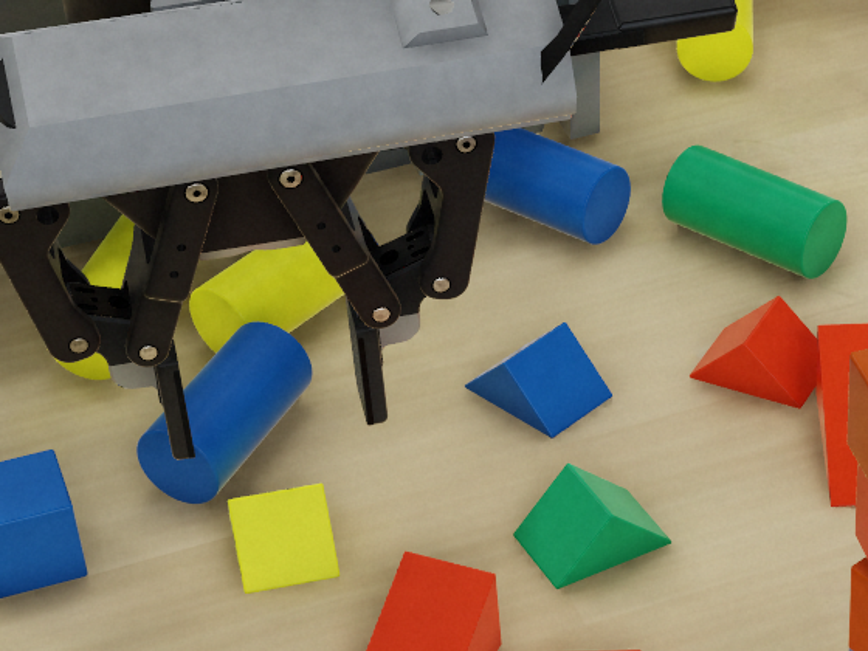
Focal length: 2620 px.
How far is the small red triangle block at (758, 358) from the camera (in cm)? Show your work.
Actual span ≈ 3.5 cm
Opposite edges: (748, 395), (776, 296)
Span in pixels = √((776 - 748)² + (395 - 296)²) = 103 px
Distance = focal length · actual span / span in pixels = 2620 · 3.5 / 103 = 89.0 cm
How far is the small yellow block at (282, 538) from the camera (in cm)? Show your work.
Actual span ≈ 2.9 cm
Opposite edges: (235, 547), (331, 529)
Span in pixels = √((331 - 235)² + (547 - 529)²) = 98 px
Distance = focal length · actual span / span in pixels = 2620 · 2.9 / 98 = 77.5 cm
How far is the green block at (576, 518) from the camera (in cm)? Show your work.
Actual span ≈ 3.3 cm
Opposite edges: (550, 486), (614, 565)
Span in pixels = √((614 - 550)² + (565 - 486)²) = 102 px
Distance = focal length · actual span / span in pixels = 2620 · 3.3 / 102 = 84.8 cm
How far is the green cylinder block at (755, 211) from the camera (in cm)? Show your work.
Actual span ≈ 6.7 cm
Opposite edges: (666, 176), (841, 246)
Span in pixels = √((841 - 666)² + (246 - 176)²) = 188 px
Distance = focal length · actual span / span in pixels = 2620 · 6.7 / 188 = 93.4 cm
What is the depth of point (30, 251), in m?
0.704
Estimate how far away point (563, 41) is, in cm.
60.7
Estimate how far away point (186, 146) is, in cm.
59.5
